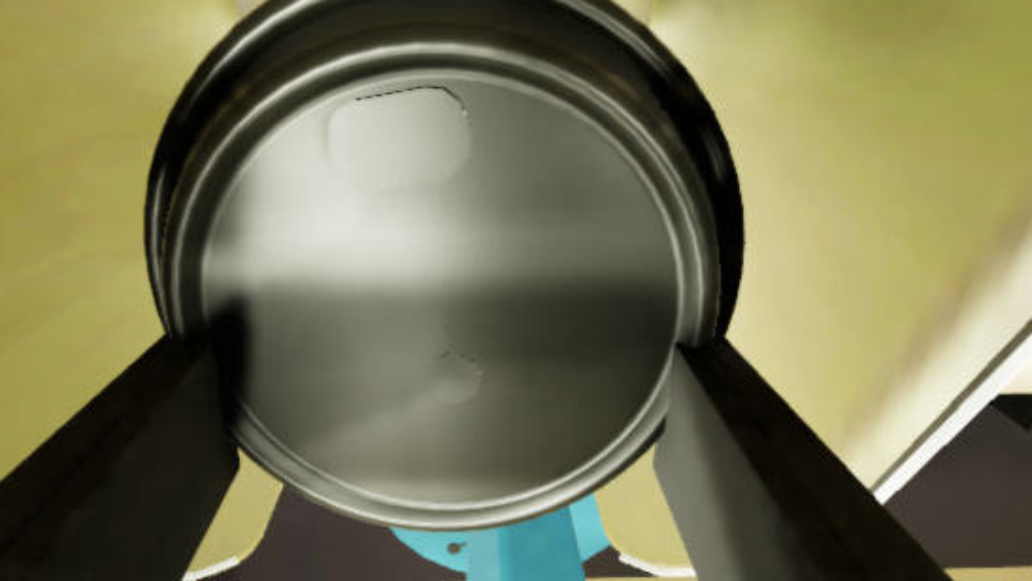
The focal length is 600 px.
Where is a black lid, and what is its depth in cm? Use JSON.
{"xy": [385, 183], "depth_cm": 7.0}
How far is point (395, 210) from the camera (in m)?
0.073
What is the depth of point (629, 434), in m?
0.088
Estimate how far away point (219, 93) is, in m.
0.079
